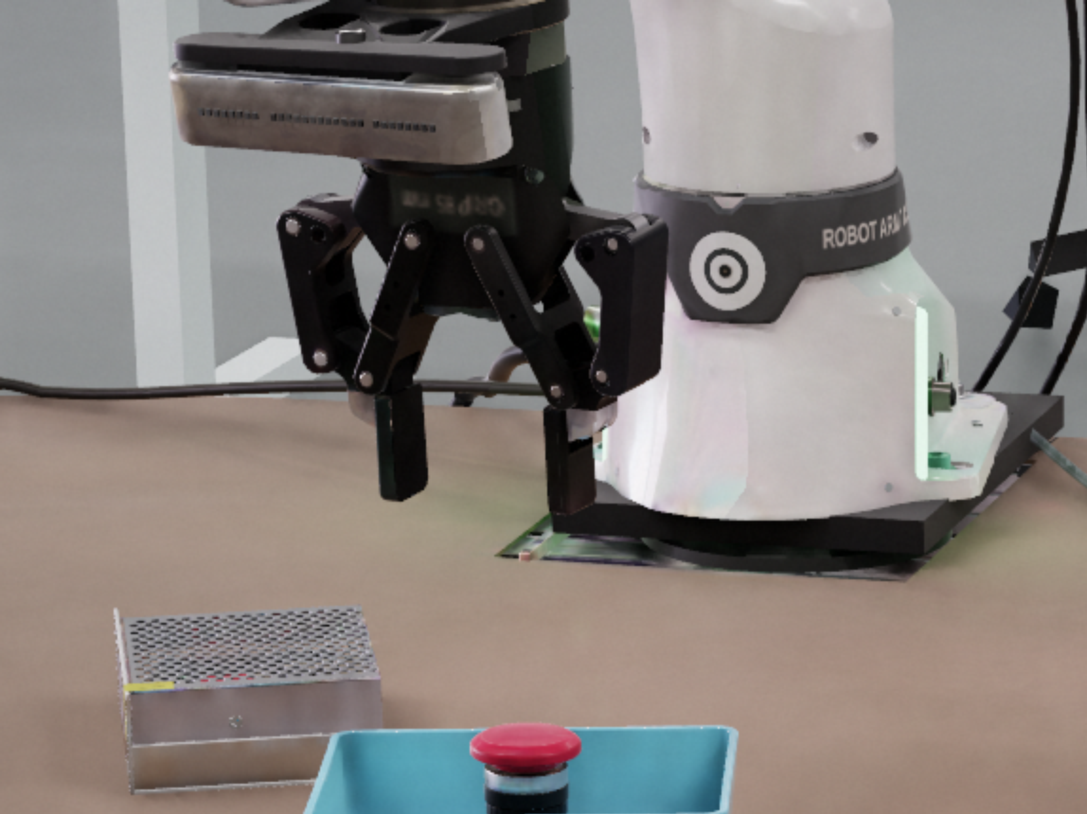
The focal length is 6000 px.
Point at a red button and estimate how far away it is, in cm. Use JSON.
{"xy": [531, 760], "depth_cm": 206.1}
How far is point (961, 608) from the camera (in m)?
2.534
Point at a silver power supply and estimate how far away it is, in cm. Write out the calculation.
Position in the image: (184, 701)
Opposite edges: (119, 701), (380, 688)
Size in pixels = sqrt((380 - 119)^2 + (701 - 688)^2) = 261 px
True size: about 9.9 cm
Depth = focal length * true size / size in pixels = 6000 * 9.9 / 261 = 227.6 cm
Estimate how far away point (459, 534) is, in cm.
266.5
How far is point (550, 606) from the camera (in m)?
2.546
